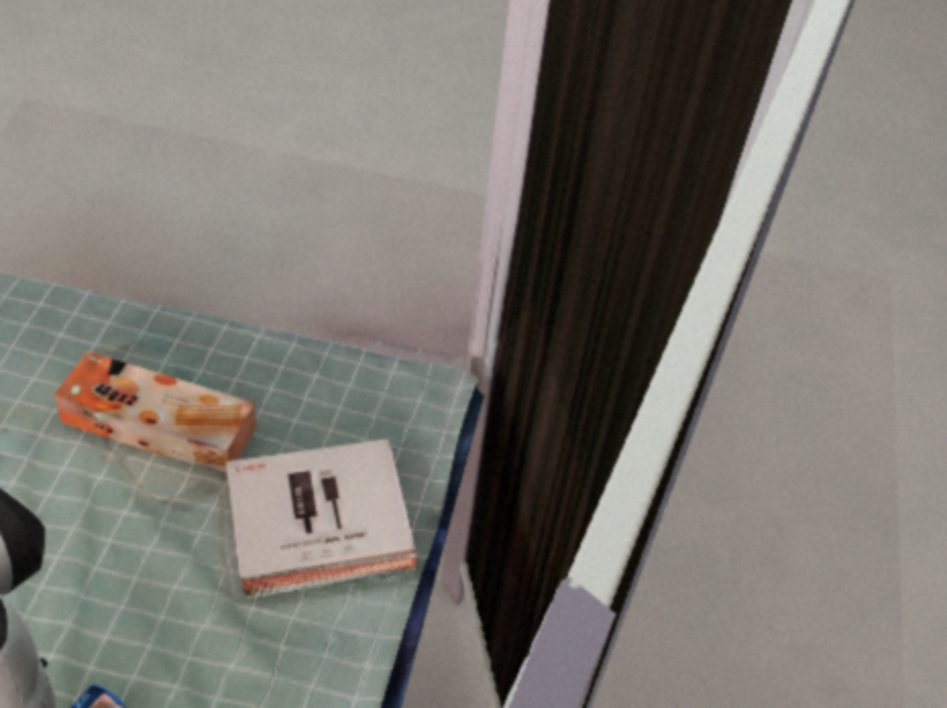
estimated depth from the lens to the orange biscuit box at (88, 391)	1.5 meters
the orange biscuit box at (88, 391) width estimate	0.1 meters
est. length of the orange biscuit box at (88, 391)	0.2 meters
